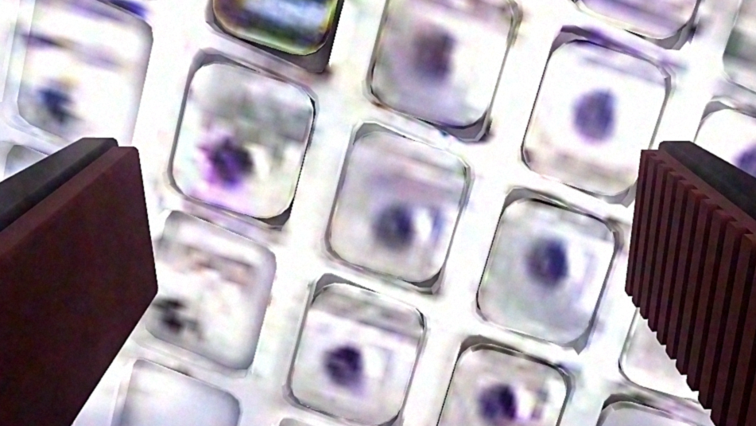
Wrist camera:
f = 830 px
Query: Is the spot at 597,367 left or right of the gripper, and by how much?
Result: 7.7 cm right.
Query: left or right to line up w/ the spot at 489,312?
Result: Going by the photo, right.
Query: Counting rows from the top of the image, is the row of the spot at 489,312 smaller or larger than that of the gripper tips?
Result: The row number is larger for the spot at 489,312.
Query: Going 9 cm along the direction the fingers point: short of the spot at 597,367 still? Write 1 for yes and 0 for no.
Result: 1
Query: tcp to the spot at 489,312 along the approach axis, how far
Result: Close to 17.1 cm.
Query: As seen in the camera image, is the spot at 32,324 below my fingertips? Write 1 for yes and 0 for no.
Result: 1.
